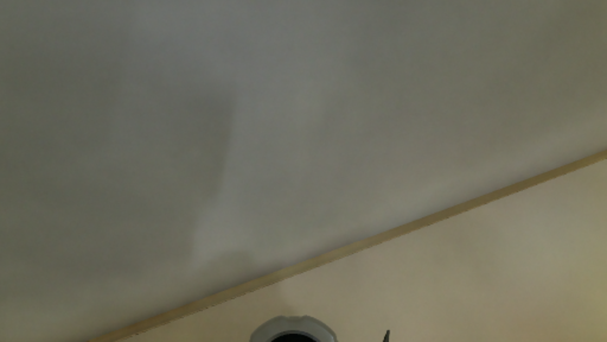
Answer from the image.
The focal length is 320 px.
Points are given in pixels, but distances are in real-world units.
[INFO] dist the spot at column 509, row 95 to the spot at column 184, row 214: 10.4 centimeters
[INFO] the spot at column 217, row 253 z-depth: 12.5 centimeters
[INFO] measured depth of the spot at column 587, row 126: 15.9 centimeters
